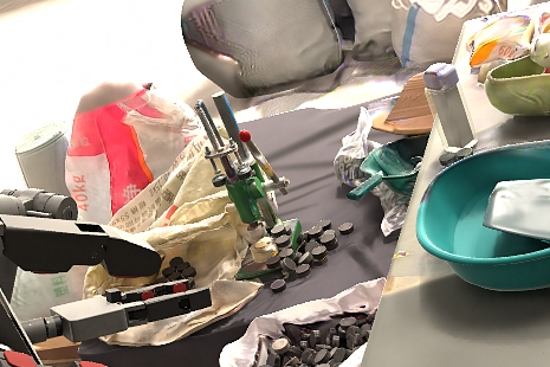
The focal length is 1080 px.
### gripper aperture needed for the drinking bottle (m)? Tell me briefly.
A gripper closing on the drinking bottle needs an opening of about 0.07 m.

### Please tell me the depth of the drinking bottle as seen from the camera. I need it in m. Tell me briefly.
The drinking bottle lies at roughly 2.09 m from the camera.

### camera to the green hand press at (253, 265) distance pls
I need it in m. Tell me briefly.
Looking through the camera, the green hand press at (253, 265) is about 2.38 m away.

